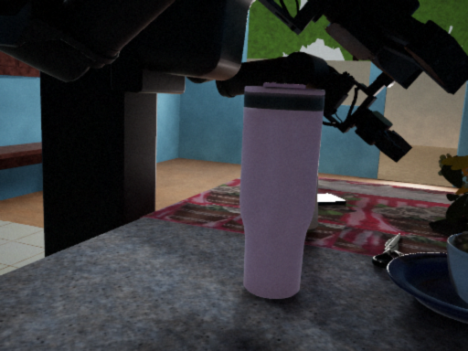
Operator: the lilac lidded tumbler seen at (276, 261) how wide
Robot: Probably around 85 mm.
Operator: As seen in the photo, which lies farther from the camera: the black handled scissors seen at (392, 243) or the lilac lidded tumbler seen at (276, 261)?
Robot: Looks like the black handled scissors.
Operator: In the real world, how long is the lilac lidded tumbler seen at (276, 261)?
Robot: It's about 230 mm long.
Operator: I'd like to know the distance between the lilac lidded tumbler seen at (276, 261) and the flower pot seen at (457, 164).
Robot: My estimate is 215 mm.
